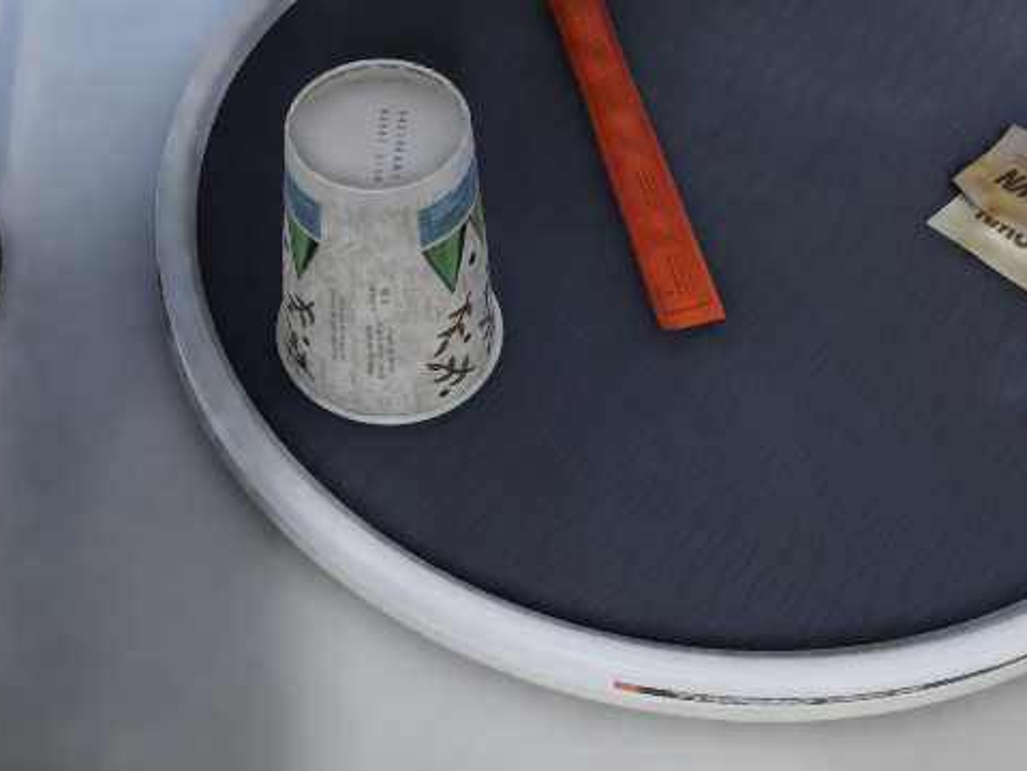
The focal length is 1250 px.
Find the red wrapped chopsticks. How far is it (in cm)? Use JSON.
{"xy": [677, 245], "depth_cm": 49.8}
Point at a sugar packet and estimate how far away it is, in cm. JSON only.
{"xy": [980, 243], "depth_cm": 49.1}
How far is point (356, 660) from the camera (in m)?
0.44
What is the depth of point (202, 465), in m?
0.49
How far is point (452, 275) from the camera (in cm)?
42.0
